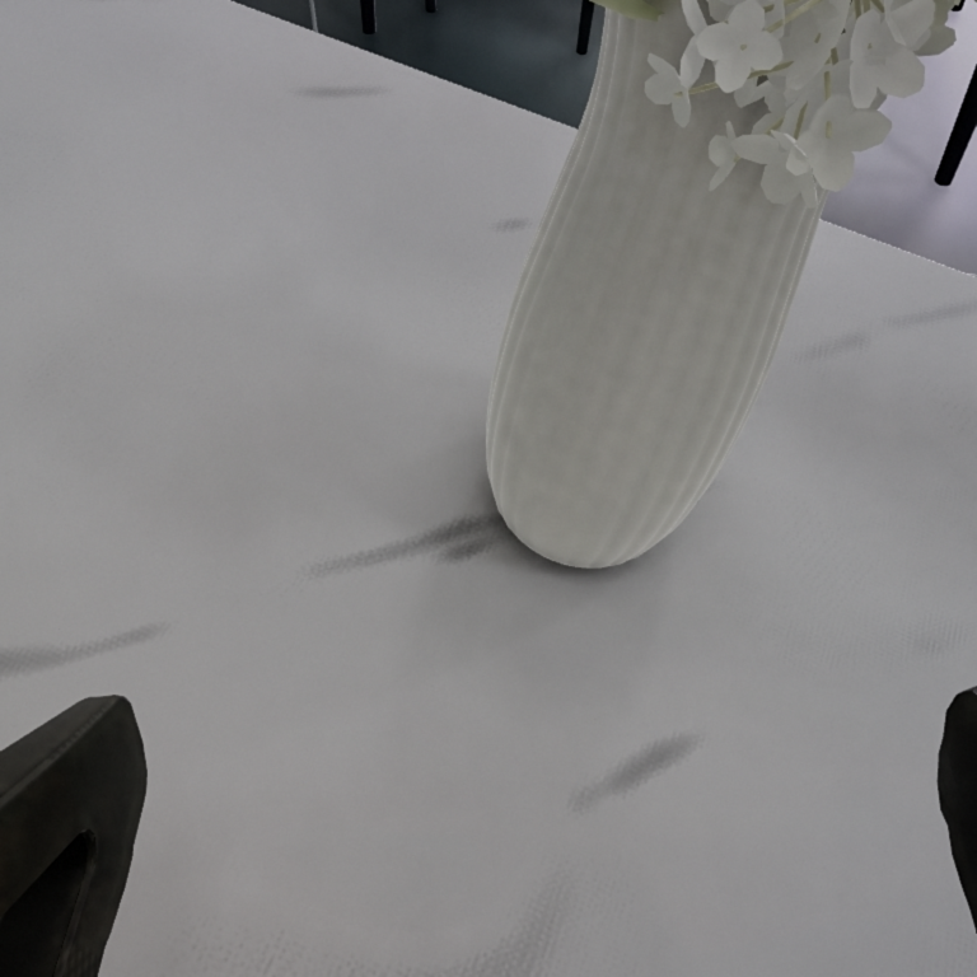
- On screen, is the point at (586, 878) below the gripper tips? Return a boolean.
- True.
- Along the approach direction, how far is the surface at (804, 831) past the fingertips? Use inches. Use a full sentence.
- The along-axis distance from the fingertips to the surface at (804, 831) works out to 5.5 in.
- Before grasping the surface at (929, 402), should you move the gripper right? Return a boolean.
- true
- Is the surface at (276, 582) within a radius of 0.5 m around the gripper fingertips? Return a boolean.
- true
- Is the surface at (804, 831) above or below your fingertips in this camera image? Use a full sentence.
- In the camera image, the surface at (804, 831) is below the fingertips.
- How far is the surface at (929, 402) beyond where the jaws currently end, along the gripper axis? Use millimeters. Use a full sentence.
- The along-axis distance from the fingertips to the surface at (929, 402) works out to 326 mm.
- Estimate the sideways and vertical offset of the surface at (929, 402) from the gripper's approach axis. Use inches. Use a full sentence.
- The alignment correction needed for the surface at (929, 402) in the end effector's frame is 8.4 in right and 4.4 in down.
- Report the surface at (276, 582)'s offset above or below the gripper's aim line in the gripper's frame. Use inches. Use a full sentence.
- In the gripper frame, the vertical correction needed to align with the surface at (276, 582) is 5.4 in down.
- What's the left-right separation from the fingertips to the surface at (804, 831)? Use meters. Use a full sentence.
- The side offset from the fingertips to the surface at (804, 831) works out to 0.110 m right.
